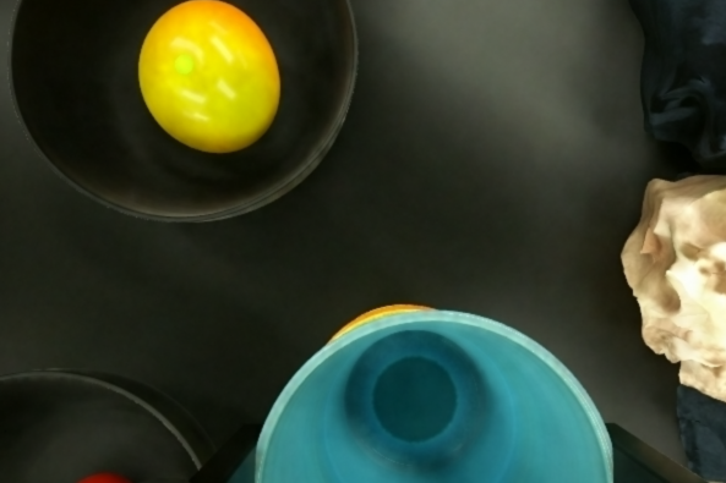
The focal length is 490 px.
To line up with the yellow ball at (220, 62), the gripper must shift left.
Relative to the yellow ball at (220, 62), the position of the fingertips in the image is lower.
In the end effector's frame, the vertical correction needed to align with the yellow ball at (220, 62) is 0.15 m up.
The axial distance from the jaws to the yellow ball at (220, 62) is 0.10 m.
